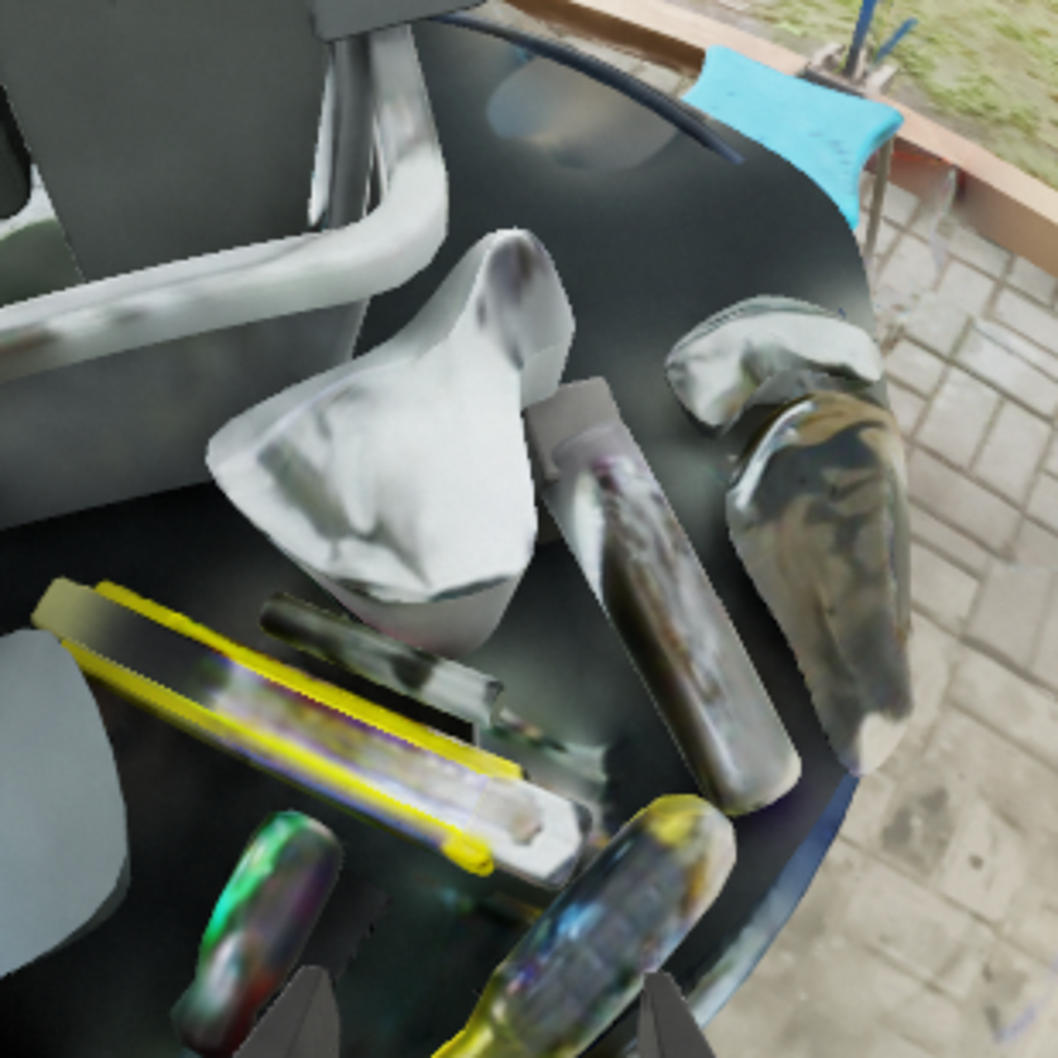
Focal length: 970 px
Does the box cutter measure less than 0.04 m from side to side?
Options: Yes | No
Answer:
Yes
